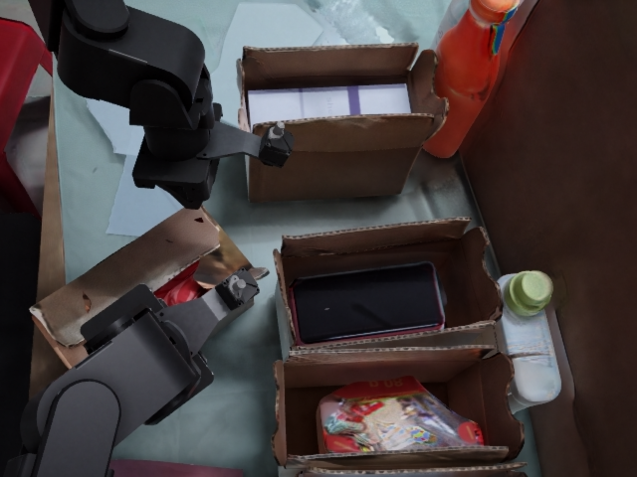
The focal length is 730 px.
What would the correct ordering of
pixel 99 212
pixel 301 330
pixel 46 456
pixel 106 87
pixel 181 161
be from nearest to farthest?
1. pixel 46 456
2. pixel 106 87
3. pixel 181 161
4. pixel 301 330
5. pixel 99 212

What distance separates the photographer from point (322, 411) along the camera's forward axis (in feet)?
2.538

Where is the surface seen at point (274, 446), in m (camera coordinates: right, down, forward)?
(-0.041, 0.193, 0.676)

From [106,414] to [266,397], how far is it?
43.8 cm

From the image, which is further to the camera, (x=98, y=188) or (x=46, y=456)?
(x=98, y=188)

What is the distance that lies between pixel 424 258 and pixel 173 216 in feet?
0.984

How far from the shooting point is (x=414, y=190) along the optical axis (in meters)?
1.000

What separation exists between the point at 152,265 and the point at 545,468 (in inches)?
20.28

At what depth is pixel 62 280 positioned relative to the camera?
917mm

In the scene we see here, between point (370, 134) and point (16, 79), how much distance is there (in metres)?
0.781

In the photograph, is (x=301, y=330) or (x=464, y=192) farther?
(x=464, y=192)

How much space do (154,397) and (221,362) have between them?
0.407 meters

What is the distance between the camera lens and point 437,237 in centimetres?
81.2

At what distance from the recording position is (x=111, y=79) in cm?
58.2

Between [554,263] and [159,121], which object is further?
[554,263]

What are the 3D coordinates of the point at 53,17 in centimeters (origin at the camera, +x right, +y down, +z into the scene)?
(-21.3, -17.8, 58.5)

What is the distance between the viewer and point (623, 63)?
0.639 m

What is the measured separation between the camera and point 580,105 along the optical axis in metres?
0.708

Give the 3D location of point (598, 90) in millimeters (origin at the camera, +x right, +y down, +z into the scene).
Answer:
(260, -137, 678)

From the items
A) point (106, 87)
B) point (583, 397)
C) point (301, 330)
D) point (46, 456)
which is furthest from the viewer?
point (301, 330)

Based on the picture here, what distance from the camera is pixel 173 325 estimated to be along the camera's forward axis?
0.561m

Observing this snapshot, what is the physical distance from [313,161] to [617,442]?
0.448 metres

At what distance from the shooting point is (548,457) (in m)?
0.852
